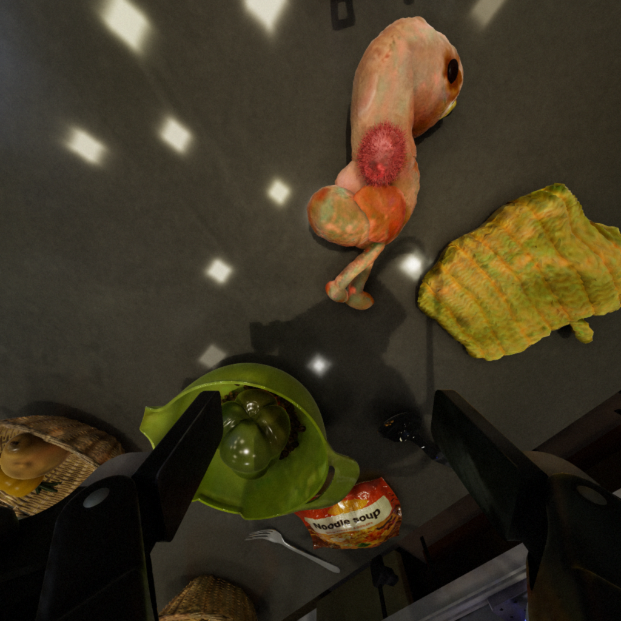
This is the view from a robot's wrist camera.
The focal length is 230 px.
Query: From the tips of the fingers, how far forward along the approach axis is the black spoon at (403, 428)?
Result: 190 mm
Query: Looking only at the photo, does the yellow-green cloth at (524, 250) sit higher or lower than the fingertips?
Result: higher
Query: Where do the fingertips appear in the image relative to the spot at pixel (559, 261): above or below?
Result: below
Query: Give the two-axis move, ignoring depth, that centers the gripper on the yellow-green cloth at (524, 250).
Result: 203 mm right and 69 mm up
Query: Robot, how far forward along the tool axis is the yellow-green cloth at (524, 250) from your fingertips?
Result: 136 mm
